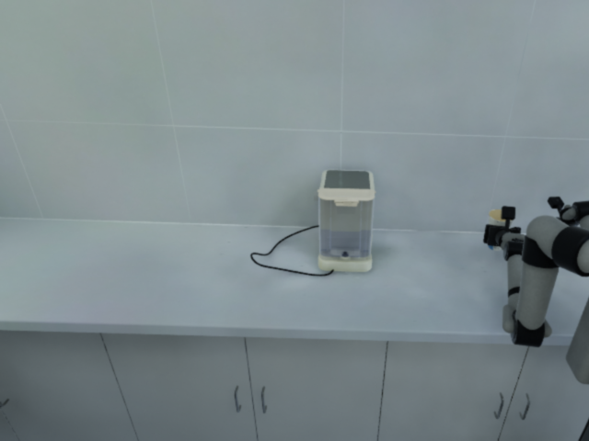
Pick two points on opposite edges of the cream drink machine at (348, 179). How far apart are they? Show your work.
True size: about 18.2 cm
Endpoints: (321, 178), (373, 180)
Size in the image = sqrt((373 - 321)^2 + (180 - 178)^2) = 52 px
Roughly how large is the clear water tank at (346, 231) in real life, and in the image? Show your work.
True size: about 24.3 cm
Endpoints: (346, 188), (346, 258)
Size in the image = 258 - 188 = 70 px
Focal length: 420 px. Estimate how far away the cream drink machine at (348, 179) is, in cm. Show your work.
Depth = focal length * true size / size in the image = 420 * 18.2 / 52 = 147.0 cm
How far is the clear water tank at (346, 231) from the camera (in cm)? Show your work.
Depth = focal length * true size / size in the image = 420 * 24.3 / 70 = 145.8 cm
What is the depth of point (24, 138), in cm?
155.5
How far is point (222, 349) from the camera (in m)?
1.357
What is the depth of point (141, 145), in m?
1.567
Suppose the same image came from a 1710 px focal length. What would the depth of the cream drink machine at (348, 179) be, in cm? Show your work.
Depth = focal length * true size / size in the image = 1710 * 18.2 / 52 = 598.5 cm
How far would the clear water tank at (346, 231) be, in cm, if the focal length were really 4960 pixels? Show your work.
Depth = focal length * true size / size in the image = 4960 * 24.3 / 70 = 1721.8 cm
